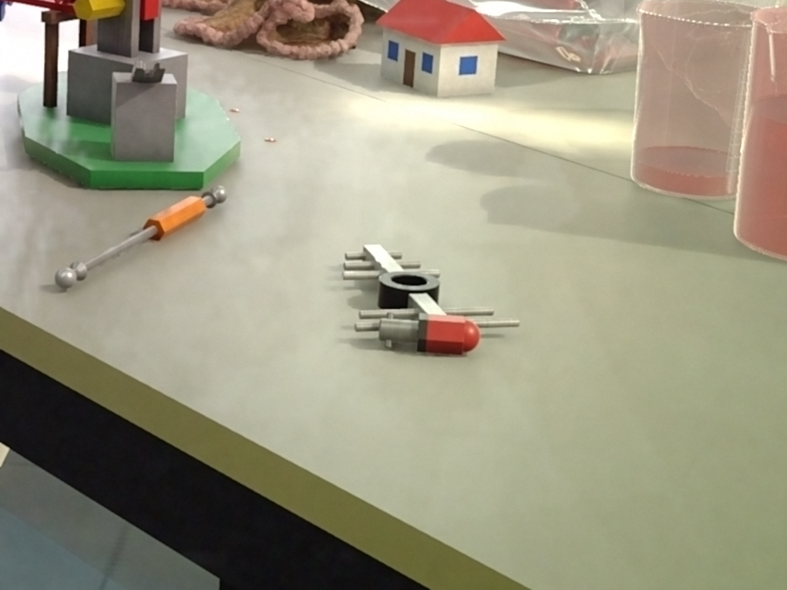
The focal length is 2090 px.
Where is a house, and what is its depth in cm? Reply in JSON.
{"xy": [447, 51], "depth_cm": 128.6}
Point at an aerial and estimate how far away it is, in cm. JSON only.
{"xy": [399, 299], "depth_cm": 87.4}
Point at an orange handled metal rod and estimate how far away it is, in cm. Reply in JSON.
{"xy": [175, 217], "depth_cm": 96.2}
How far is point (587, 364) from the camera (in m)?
0.837
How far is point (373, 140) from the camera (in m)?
1.173
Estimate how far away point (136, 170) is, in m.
1.031
